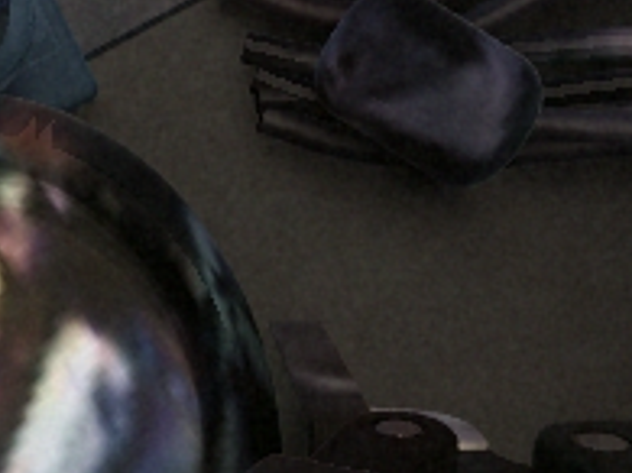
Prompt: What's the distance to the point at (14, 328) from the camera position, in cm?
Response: It's 14.9 centimetres away.

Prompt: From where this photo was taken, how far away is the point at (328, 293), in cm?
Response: Roughly 24.5 centimetres from the viewpoint.

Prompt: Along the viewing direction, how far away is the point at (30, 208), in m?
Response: 0.150 metres from the camera.

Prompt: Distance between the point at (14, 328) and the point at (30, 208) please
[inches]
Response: Straight line: 0.5 inches.

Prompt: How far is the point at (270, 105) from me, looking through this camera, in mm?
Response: Around 238 millimetres.

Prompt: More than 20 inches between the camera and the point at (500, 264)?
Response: No.

